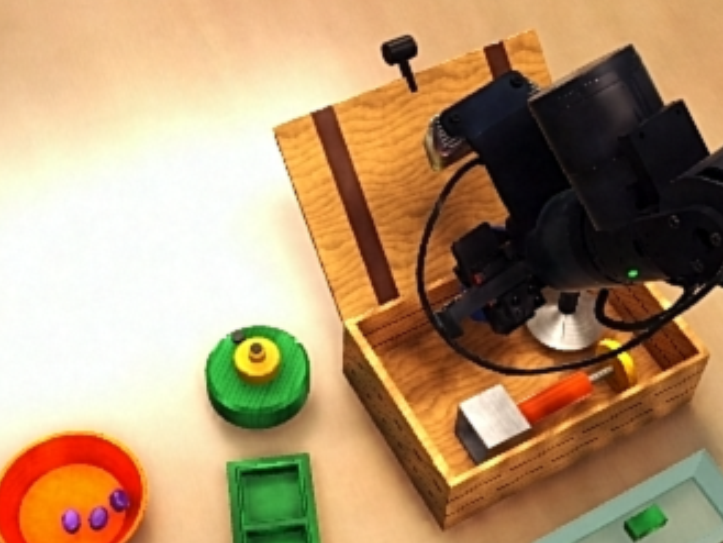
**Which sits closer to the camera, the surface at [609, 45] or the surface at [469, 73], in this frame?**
the surface at [469, 73]

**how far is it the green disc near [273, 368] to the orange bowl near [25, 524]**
18.2cm

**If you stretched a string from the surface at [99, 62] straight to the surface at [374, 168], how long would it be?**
32.9cm

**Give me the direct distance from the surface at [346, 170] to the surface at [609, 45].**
36.3cm

